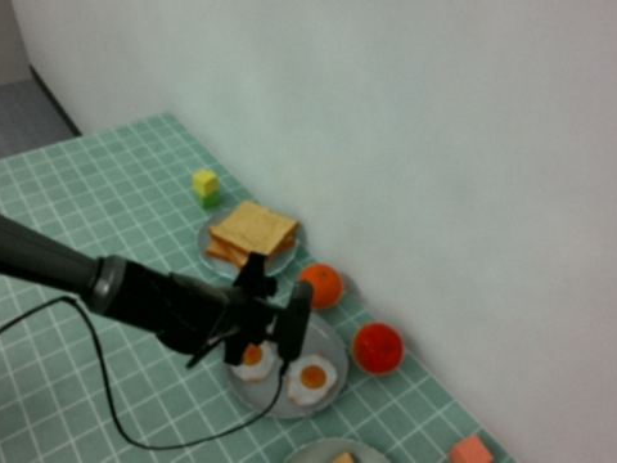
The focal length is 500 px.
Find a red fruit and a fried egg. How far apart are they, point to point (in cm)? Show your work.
Red fruit: at (382, 353), depth ≈ 69.5 cm
Fried egg: at (306, 387), depth ≈ 70.5 cm
Offset across the image ≈ 11.6 cm
Depth offset = 70.5 - 69.5 = 1.0 cm
Distance = √(offset across the image² + depth offset²) = √(11.6² + 1.0²) = 11.6 cm
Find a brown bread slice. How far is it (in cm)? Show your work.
Location: (248, 228)
Edges: (224, 219), (282, 243)
Size in the image = √((282 - 224)² + (243 - 219)²) = 63 px
True size ≈ 11.3 cm
Distance = focal length × true size / size in the image = 500 × 11.3 / 63 = 89.7 cm
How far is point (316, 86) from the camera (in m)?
0.723
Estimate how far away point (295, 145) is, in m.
0.831
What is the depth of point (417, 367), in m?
0.753
